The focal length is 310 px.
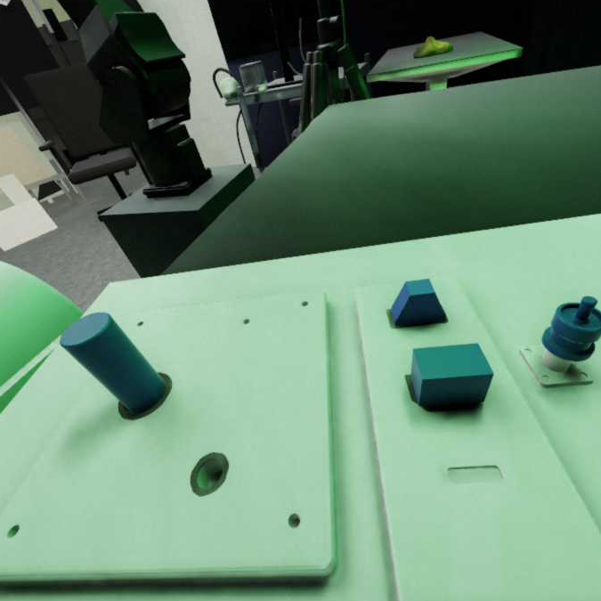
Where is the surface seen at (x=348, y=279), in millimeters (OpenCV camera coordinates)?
(28, -13, 177)

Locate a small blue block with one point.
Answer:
(417,293)

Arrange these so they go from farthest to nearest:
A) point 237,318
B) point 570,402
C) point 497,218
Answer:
point 497,218 > point 237,318 > point 570,402

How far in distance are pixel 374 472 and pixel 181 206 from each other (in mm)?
332

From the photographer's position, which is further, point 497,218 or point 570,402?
point 497,218

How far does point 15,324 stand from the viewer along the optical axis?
11.01 inches

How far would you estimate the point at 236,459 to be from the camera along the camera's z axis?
104 mm

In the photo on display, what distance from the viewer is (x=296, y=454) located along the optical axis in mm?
101

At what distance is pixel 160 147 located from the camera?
1.125ft

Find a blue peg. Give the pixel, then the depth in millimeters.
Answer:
(104, 353), 106 millimeters

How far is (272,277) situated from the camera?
0.635 feet

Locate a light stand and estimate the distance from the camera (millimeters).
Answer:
(319, 84), 592 millimeters

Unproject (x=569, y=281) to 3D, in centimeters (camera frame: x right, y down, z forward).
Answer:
(12.9, -0.9, 14.1)

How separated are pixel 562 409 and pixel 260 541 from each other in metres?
0.10

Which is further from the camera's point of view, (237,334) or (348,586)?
(237,334)

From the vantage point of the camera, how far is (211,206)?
0.35 metres

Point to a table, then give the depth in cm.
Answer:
(456,62), 115.0 cm

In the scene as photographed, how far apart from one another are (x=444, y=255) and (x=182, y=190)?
1.007ft

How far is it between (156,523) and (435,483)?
0.08 m

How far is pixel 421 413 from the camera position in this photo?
0.334 ft

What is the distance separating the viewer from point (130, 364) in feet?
0.38
